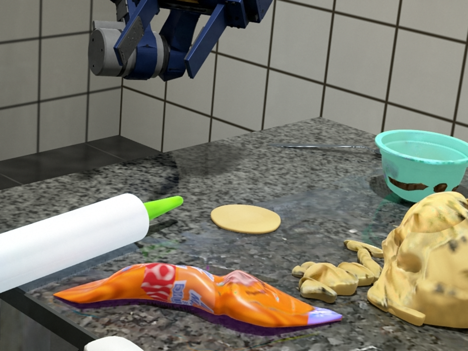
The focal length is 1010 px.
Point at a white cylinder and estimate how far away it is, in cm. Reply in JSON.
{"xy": [101, 229], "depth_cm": 92.3}
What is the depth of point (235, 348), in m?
0.81
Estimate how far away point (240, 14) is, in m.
1.06
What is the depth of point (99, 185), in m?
1.13
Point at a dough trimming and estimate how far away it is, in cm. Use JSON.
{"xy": [322, 293], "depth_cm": 90.3}
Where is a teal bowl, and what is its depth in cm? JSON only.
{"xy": [448, 165], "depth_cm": 112.4}
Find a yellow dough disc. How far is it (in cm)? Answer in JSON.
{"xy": [254, 224], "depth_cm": 105.2}
